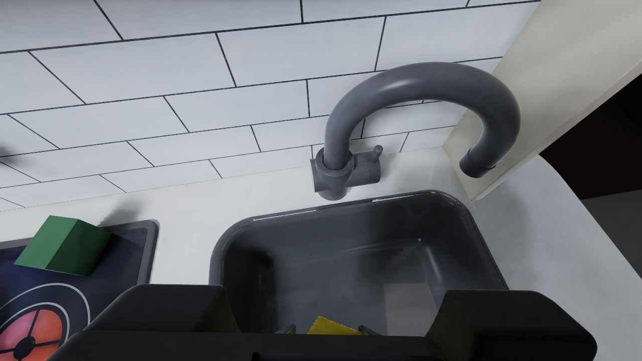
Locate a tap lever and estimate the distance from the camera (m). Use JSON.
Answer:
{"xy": [371, 159], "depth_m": 0.212}

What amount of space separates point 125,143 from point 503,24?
0.944 ft

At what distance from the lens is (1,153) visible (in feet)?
0.601

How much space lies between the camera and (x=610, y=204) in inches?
32.58

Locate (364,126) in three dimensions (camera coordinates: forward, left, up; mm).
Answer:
(224, -40, 50)

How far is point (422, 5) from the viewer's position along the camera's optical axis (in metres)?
0.140

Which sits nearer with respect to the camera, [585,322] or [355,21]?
[355,21]

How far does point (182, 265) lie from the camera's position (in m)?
0.214

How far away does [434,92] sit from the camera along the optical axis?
0.415 feet

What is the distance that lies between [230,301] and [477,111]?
0.228 meters

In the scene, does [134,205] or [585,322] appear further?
[134,205]

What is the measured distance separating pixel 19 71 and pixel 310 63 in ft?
0.543

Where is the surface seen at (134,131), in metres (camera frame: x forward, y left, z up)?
(0.186, 0.143, 0.038)

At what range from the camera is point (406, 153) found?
0.271 meters

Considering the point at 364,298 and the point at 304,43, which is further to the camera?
the point at 364,298

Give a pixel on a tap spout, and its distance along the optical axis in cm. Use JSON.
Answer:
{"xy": [479, 93], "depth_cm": 12.4}

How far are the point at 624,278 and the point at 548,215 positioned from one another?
6.7 cm

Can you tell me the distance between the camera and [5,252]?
219 millimetres

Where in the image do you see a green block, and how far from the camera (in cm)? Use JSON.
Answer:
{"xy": [46, 249], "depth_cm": 18.2}

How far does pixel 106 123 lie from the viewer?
0.576 feet
